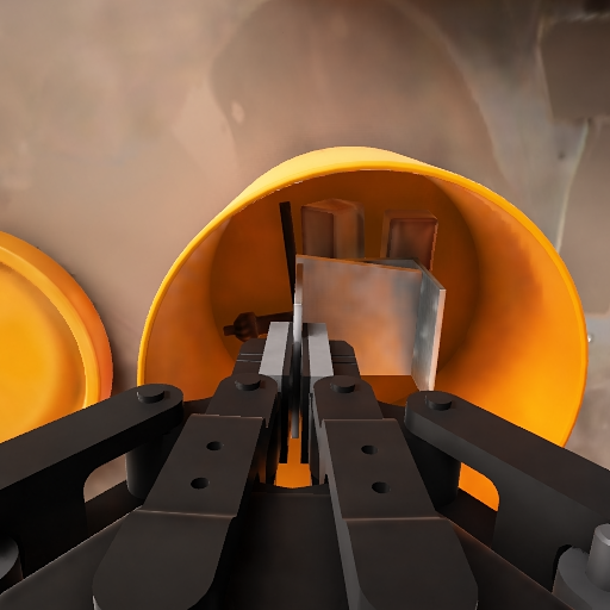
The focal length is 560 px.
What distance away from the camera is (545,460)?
0.296ft

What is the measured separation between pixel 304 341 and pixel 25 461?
7.0 centimetres

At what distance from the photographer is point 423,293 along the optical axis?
180 mm

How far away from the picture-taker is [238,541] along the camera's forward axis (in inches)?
2.79

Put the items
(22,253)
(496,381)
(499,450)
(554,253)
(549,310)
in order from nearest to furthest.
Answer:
(499,450) → (554,253) → (549,310) → (496,381) → (22,253)

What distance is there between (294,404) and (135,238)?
0.362ft

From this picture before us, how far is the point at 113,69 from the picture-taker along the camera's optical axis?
0.20 meters

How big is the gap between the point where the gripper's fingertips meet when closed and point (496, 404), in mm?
74

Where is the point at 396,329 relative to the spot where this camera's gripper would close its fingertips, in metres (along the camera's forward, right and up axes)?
(0.029, 0.032, 0.008)

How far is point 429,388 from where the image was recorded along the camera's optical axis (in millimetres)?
177

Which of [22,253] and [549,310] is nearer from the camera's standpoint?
[549,310]

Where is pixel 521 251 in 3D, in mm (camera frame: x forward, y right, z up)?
(155, 60, 15)

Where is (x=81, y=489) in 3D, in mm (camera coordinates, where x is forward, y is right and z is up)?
(91, -36, -30)

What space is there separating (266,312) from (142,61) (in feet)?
0.34

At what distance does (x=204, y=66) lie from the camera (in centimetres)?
20.0

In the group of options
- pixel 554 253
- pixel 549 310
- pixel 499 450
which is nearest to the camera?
pixel 499 450

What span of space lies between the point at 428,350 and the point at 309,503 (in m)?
0.10

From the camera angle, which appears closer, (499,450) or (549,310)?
(499,450)

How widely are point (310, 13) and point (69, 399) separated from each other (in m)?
0.18

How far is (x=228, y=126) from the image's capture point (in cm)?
20.6

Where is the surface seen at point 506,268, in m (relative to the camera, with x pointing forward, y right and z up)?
(0.181, 0.065, 0.012)

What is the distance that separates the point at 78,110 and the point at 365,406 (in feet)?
0.54

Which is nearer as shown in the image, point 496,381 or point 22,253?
point 496,381

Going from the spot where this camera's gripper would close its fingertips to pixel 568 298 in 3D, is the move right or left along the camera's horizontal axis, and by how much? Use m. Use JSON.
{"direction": "right", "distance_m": 0.066}

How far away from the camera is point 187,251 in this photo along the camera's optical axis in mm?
130

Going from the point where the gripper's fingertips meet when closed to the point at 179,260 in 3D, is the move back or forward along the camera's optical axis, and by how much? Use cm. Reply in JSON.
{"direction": "back", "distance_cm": 2.1}

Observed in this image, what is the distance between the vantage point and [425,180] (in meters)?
0.21
